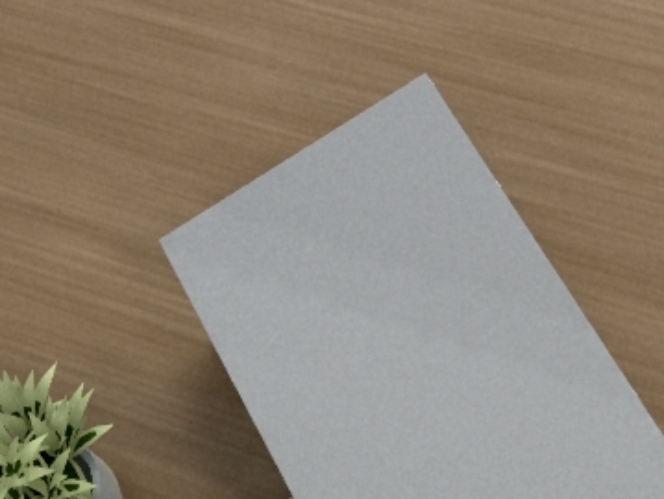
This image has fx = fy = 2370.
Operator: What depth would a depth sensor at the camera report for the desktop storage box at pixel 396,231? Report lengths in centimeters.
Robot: ~97.8 centimeters
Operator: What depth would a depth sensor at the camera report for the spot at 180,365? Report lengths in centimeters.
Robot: ~108.2 centimeters
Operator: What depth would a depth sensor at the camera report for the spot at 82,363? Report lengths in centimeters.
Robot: ~110.1 centimeters
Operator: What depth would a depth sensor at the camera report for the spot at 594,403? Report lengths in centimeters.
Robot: ~91.1 centimeters
